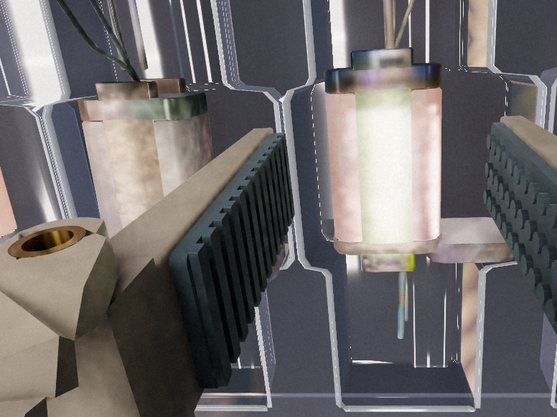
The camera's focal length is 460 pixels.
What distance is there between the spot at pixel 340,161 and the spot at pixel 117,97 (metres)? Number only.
0.05
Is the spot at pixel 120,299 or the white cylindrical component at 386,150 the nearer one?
spot at pixel 120,299
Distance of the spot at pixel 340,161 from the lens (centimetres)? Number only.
10
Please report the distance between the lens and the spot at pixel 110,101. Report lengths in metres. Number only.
0.10
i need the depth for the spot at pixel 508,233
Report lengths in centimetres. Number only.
8
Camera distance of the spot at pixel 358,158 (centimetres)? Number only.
10
